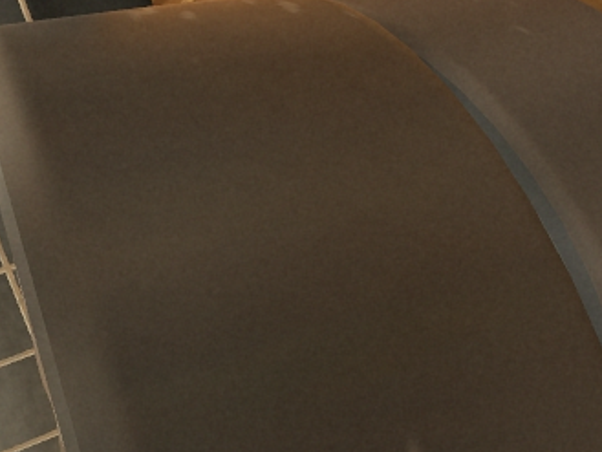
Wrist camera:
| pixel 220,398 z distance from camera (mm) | 54 |
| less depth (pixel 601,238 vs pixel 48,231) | pixel 48,231 |
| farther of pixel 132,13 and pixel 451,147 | pixel 132,13 |
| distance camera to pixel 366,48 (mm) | 82 |
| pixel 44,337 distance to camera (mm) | 54 |
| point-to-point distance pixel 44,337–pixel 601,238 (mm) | 80 |
